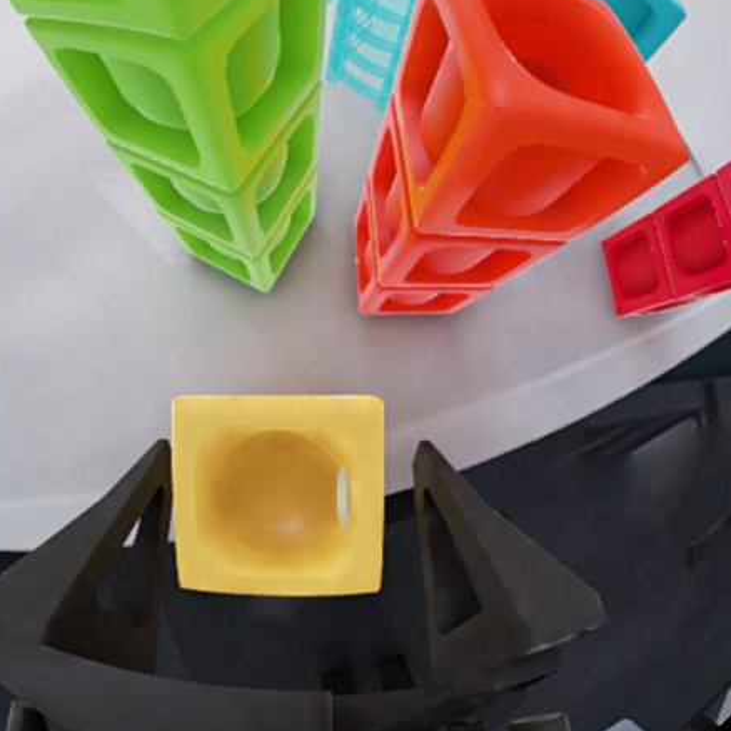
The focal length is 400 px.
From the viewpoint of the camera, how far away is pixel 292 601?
1.858 ft

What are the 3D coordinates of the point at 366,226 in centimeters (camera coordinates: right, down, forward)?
(0.1, -5.9, 16.5)

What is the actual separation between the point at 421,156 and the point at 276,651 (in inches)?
28.82

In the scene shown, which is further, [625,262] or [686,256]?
[625,262]

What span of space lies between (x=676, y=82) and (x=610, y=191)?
1.044 feet

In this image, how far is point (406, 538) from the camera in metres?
0.602

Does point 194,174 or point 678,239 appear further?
point 678,239

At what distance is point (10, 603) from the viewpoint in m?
0.046

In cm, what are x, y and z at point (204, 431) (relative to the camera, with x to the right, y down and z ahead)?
(-3.2, 1.4, 7.5)

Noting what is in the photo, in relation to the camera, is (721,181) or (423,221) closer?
(423,221)

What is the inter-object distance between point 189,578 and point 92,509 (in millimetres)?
31

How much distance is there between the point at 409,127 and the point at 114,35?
0.214 ft

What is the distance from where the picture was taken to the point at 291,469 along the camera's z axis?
0.296 ft

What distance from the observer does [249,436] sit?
0.272 feet

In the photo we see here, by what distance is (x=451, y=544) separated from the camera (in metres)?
0.116

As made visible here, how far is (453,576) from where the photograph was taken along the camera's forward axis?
0.111m

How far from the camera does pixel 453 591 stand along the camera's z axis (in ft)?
0.358
